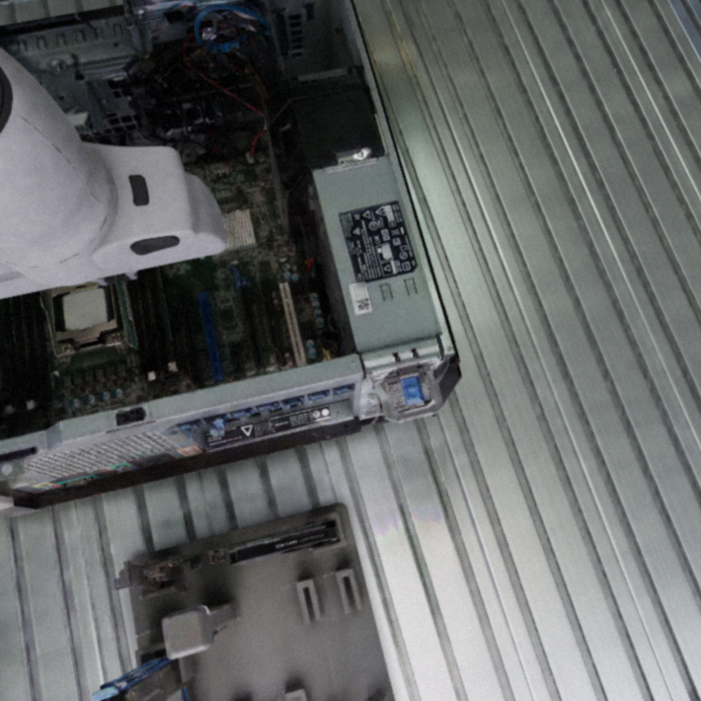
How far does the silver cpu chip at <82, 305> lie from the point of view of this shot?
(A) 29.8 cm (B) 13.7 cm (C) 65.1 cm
C
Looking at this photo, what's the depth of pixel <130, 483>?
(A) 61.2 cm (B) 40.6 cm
A
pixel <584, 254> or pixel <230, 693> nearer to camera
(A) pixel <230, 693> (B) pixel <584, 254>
A
